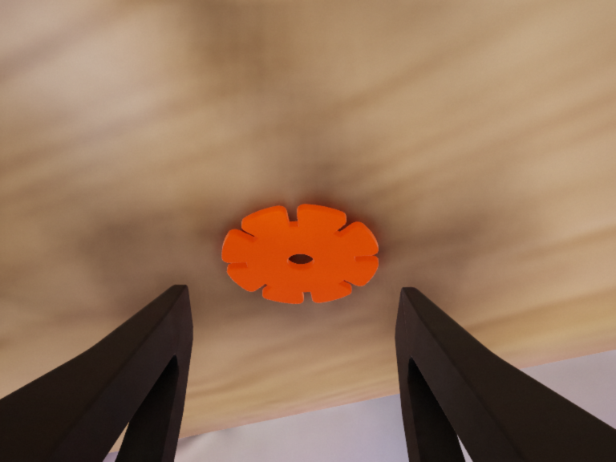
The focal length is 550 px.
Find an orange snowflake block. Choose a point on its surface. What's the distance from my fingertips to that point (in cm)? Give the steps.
Where the fingertips would meet: pixel (294, 308), depth ≈ 11.8 cm
Orange snowflake block: pixel (261, 252), depth ≈ 11.4 cm
Forward = object depth - fingertip depth = 11.4 - 11.8 = -0.4 cm
Right of the fingertips ≈ -0.7 cm
Down from the fingertips ≈ -1.2 cm
Distance = √(forward² + right² + down²) = √((-0.4)² + (-0.7)² + (-1.2)²) = 1.4 cm
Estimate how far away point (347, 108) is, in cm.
8.9
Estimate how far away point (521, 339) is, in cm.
14.7
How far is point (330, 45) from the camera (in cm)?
8.0
